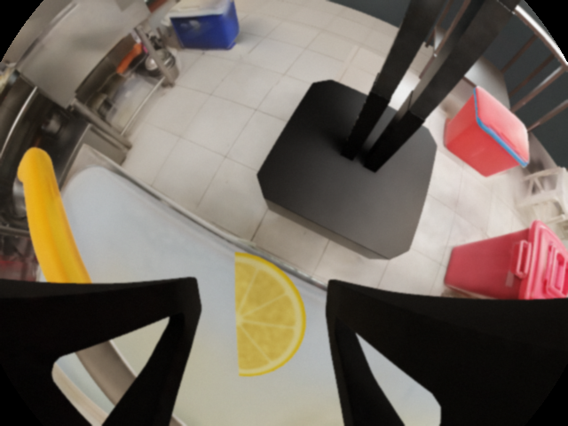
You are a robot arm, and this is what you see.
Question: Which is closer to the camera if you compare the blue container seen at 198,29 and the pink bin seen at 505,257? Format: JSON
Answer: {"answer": "pink bin"}

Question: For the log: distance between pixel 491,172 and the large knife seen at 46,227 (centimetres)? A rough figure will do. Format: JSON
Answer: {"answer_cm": 164}

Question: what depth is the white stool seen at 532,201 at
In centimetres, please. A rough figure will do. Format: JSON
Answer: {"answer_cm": 79}

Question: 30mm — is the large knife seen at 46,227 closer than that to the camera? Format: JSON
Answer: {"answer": false}

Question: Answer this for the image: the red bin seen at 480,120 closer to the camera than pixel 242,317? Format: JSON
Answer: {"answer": false}

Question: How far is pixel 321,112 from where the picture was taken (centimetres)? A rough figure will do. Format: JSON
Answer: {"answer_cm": 80}

